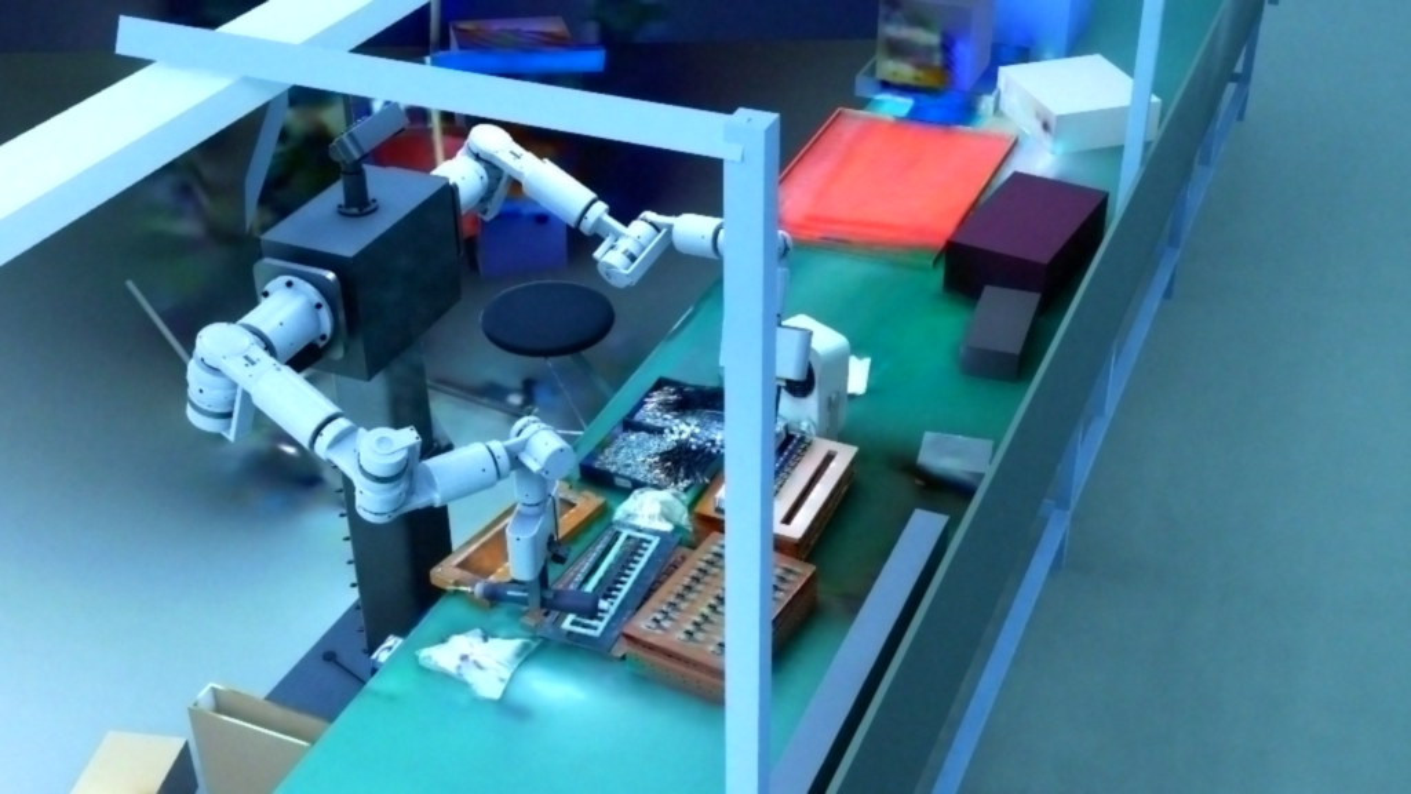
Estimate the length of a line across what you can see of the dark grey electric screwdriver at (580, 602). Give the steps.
True size ≈ 11.5 cm
Edge pixels: (540, 598), (610, 605)
Size in pixels = √((610 − 540)² + (605 − 598)²) = 70 px
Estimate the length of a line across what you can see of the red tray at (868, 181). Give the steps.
True size ≈ 50.3 cm
Edge pixels: (782, 173), (978, 202)
Size in pixels = √((978 − 782)² + (202 − 173)²) = 198 px
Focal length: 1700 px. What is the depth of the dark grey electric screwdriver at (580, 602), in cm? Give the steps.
Distance from the camera = focal length × true size / size in pixels = 1700 × 11.5 / 70 = 279.3 cm
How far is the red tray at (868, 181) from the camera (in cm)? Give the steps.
Distance from the camera = focal length × true size / size in pixels = 1700 × 50.3 / 198 = 431.9 cm
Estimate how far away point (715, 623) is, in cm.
273.0
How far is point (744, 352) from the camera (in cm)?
150.3
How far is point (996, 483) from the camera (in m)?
2.67
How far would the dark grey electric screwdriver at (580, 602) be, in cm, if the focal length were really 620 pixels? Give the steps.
Distance from the camera = focal length × true size / size in pixels = 620 × 11.5 / 70 = 101.9 cm
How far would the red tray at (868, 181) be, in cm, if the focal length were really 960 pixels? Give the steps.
Distance from the camera = focal length × true size / size in pixels = 960 × 50.3 / 198 = 243.9 cm
